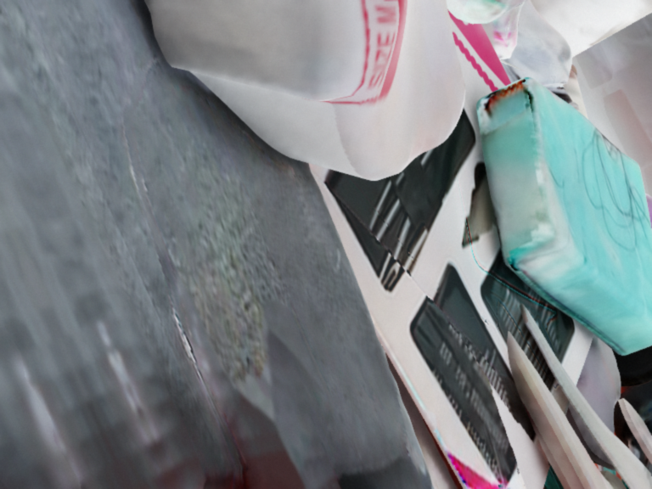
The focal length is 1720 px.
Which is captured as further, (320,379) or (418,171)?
(418,171)

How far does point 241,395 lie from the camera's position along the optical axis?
30.2cm

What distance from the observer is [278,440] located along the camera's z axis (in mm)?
308

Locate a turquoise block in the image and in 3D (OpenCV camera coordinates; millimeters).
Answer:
[527,131], at (62, -35, 528)

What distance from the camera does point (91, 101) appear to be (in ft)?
0.977

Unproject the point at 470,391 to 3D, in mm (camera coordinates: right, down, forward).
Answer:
(41, 42, 485)

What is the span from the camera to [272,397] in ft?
1.028

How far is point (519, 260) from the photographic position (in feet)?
1.711

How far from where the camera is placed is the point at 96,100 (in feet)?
0.984

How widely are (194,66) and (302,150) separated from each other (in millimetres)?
40

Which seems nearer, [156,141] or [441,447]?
[156,141]

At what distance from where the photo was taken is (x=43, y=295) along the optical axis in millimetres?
253

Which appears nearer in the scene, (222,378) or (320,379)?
(222,378)

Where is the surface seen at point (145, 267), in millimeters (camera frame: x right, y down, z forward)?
(-30, 4, 289)

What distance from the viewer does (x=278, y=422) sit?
1.021 ft

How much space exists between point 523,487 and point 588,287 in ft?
0.246

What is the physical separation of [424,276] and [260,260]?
15.1 cm

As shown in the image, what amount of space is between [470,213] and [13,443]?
307 mm
